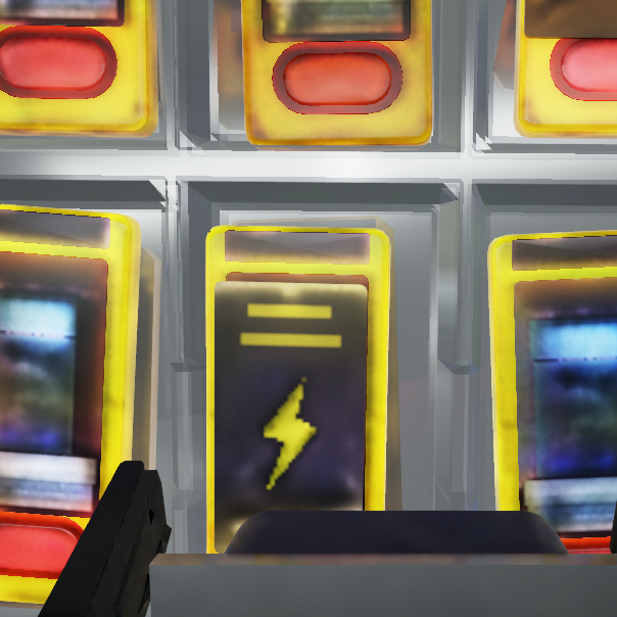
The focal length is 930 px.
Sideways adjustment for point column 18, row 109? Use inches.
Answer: 4.5 inches left
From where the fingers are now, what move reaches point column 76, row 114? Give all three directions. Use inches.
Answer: 3.9 inches left, 0.6 inches up, 6.8 inches forward
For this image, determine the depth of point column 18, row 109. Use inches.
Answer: about 11.2 inches
